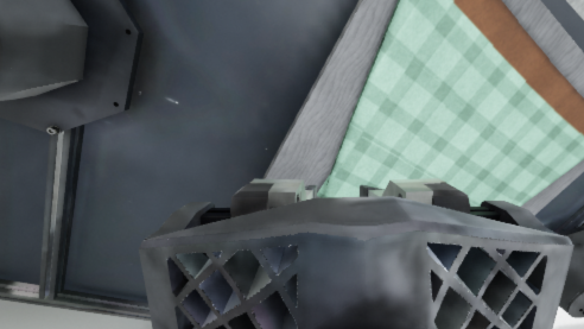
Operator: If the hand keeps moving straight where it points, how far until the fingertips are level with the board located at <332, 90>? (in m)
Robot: 0.048m
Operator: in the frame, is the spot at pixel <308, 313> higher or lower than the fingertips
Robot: Lower
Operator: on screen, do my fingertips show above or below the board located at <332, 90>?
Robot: Below
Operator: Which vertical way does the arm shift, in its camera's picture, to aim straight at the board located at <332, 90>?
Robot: Up
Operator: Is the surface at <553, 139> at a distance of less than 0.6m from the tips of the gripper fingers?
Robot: Yes
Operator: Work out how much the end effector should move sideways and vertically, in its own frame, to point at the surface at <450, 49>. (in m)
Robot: Right 0.106m and up 0.124m
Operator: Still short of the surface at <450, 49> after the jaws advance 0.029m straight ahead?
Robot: Yes
